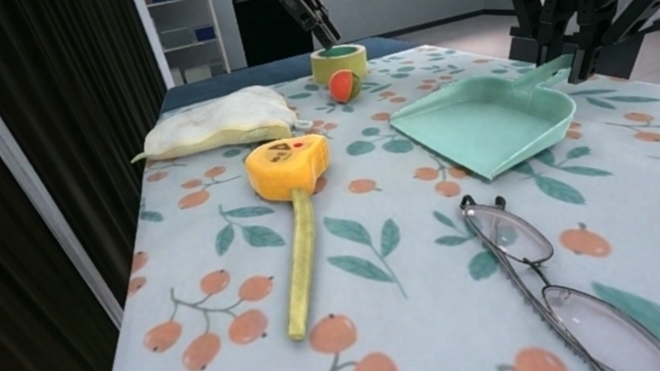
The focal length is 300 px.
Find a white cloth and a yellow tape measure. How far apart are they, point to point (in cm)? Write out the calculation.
White cloth: pixel (267, 109), depth ~ 42.5 cm
Yellow tape measure: pixel (266, 172), depth ~ 26.5 cm
Offset across the image ~ 7.4 cm
Depth offset = 42.5 - 26.5 = 16.0 cm
Distance = sqrt(offset across the image**2 + depth offset**2) = sqrt(7.4**2 + 16.0**2) = 17.6 cm
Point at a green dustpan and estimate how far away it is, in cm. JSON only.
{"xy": [469, 125], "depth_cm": 32.7}
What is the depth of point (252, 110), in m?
0.42
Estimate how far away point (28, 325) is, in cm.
47.6
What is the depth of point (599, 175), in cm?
24.5
